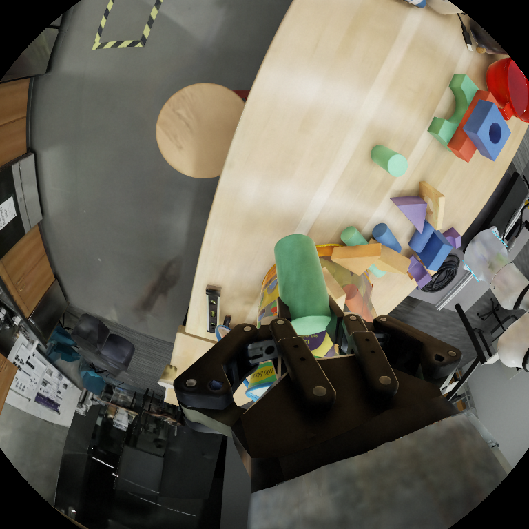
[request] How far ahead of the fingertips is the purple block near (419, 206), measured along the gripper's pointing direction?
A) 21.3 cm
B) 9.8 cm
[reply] A
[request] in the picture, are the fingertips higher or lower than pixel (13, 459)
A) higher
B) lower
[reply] A
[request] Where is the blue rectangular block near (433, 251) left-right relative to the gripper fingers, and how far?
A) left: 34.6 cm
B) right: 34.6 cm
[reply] B
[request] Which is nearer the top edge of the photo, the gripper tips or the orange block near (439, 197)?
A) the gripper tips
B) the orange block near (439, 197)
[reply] B
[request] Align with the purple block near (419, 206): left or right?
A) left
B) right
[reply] B
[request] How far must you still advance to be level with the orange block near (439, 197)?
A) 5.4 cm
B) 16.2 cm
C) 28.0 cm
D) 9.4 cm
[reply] B
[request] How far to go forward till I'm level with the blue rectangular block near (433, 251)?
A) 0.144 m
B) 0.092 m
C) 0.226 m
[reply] C
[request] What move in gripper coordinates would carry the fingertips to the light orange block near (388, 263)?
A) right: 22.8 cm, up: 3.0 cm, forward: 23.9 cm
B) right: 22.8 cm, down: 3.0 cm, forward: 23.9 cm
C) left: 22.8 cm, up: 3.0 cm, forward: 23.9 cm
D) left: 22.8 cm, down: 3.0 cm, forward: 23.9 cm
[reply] B
